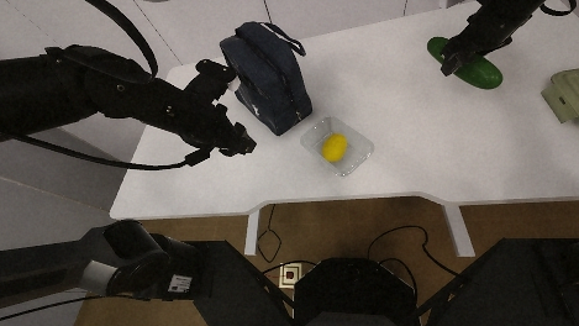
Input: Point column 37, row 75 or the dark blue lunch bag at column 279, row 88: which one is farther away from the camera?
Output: the dark blue lunch bag at column 279, row 88
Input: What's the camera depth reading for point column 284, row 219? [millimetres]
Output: 1236 mm
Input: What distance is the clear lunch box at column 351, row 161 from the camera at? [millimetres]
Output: 497 mm
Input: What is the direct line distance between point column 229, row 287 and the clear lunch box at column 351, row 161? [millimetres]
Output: 354 mm
